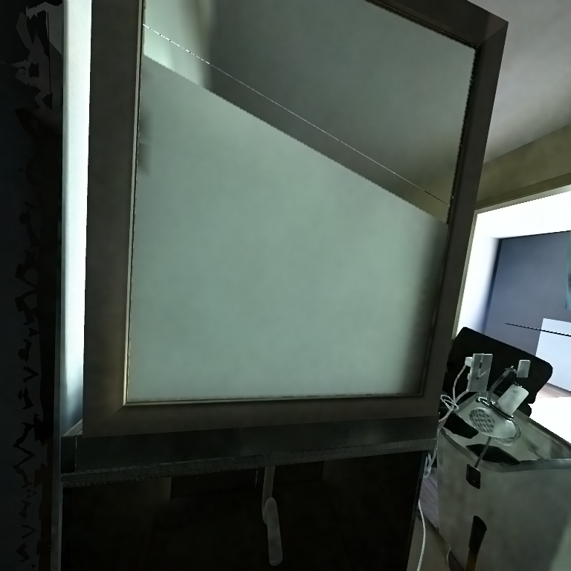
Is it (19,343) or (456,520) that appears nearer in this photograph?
(19,343)

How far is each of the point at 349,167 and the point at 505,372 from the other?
795 mm

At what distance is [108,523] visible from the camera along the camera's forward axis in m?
0.452

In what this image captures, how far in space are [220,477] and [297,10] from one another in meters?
1.709

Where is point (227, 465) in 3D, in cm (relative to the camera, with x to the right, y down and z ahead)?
(-13.2, 40.6, 39.5)

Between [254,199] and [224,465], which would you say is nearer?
[254,199]

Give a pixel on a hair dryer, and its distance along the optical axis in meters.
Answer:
[499, 410], 0.565 meters

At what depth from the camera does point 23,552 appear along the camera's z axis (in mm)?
732

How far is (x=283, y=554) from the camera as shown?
0.753 meters

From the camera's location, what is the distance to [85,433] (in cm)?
33.1

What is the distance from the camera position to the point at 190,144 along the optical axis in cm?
32.6

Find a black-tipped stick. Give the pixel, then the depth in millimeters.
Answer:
[475, 532], 664 millimeters

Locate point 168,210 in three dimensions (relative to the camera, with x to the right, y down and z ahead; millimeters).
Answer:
(-221, -142, 329)

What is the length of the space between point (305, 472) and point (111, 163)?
5.105 feet

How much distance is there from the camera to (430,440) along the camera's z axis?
0.502 meters

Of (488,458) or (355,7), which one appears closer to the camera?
(355,7)

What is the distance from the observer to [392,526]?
56.7 cm

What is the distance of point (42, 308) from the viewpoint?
1.087 metres

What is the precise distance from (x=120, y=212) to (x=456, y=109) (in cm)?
77.0
